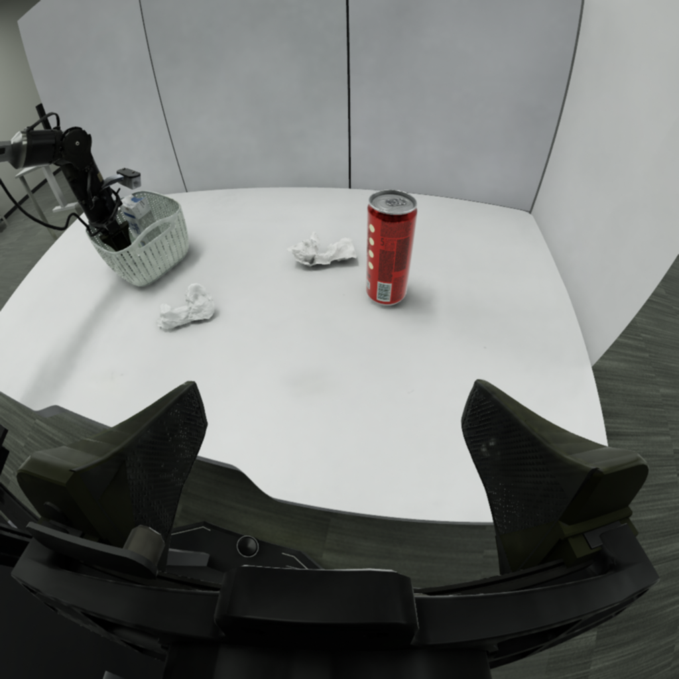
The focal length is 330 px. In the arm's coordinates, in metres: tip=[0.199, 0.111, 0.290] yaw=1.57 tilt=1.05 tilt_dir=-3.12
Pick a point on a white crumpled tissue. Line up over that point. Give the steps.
White crumpled tissue: pixel (341, 250)
Going straight down, the gripper lands at: (346, 499)
Offset right in the image ≈ -0.004 m
Offset up in the image ≈ 0.347 m
Image right, in the arm's axes = (cos(yaw), sin(yaw)) = (cos(1.57), sin(1.57)) = (0.001, 1.000)
Image up, in the arm's axes = (-sin(yaw), cos(yaw)) = (-1.000, 0.001)
Move = offset right * image right + offset up * image up = -0.004 * (0.001, 1.000) + 0.347 * (-1.000, 0.001) = (-0.347, -0.004) m
Target = tip + move = (0.199, 0.111) + (-0.347, -0.004) = (-0.148, 0.107) m
Length of the move = sqrt((-0.347)^2 + (-0.004)^2) = 0.347 m
Lined up to begin with (within 0.02 m)? 0.347 >= 0.02, so no
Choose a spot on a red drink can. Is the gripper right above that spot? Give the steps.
Red drink can: pixel (397, 240)
Going straight down, the gripper lands at: (346, 499)
Offset right in the image ≈ 0.062 m
Offset up in the image ≈ 0.247 m
Image right, in the arm's axes = (cos(yaw), sin(yaw)) = (cos(1.57), sin(1.57)) = (0.001, 1.000)
Image up, in the arm's axes = (-sin(yaw), cos(yaw)) = (-1.000, 0.001)
Move = offset right * image right + offset up * image up = 0.062 * (0.001, 1.000) + 0.247 * (-1.000, 0.001) = (-0.247, 0.062) m
Target = tip + move = (0.199, 0.111) + (-0.247, 0.062) = (-0.048, 0.173) m
Length of the move = sqrt((-0.247)^2 + 0.062^2) = 0.255 m
Lined up (within 0.02 m)? 0.255 >= 0.02, so no
